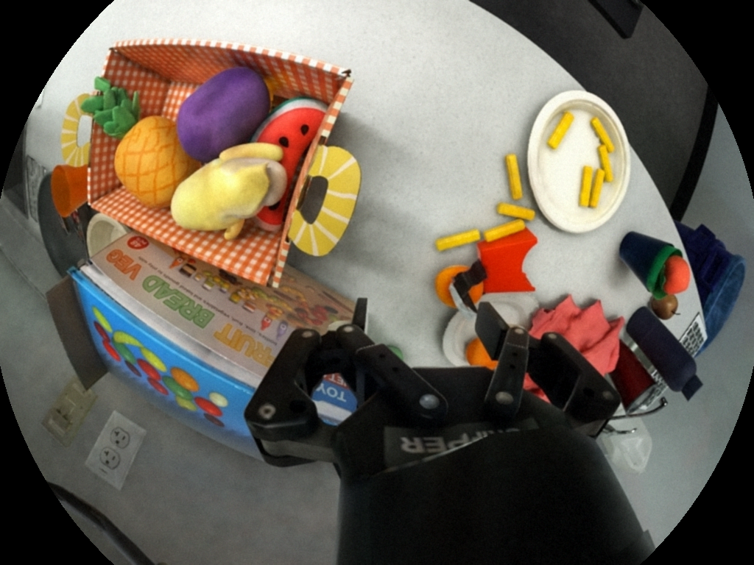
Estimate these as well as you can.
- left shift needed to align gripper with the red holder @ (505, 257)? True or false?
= false
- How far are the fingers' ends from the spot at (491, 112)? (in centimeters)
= 22.2
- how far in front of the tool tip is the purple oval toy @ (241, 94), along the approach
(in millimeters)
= 24
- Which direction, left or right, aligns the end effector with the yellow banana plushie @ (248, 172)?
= left
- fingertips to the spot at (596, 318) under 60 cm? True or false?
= true
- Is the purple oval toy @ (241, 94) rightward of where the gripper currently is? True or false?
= false
